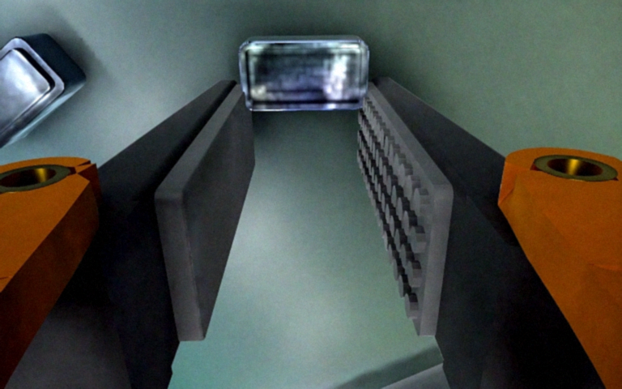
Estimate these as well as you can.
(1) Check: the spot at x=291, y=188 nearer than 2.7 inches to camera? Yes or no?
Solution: no
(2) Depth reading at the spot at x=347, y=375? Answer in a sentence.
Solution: By my estimate, the spot at x=347, y=375 is 6.0 inches from the camera.
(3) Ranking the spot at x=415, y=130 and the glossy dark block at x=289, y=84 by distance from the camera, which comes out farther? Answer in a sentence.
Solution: Of the spot at x=415, y=130 and the glossy dark block at x=289, y=84, the more distant from the viewpoint is the glossy dark block at x=289, y=84.
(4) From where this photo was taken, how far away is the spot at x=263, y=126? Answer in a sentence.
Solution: Relative to the camera, the spot at x=263, y=126 sits at a depth of 4.6 inches.
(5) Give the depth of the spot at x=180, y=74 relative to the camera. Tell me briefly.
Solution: The spot at x=180, y=74 sits 4.3 inches from the camera.
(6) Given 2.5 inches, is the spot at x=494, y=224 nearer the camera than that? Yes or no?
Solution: yes
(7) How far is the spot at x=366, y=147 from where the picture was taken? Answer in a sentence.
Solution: Seen from the camera, the spot at x=366, y=147 lies at a depth of 3.7 inches.
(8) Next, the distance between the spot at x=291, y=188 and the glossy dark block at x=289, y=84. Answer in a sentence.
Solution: The estimated distance from the glossy dark block at x=289, y=84 to the spot at x=291, y=188 is 1.4 inches.
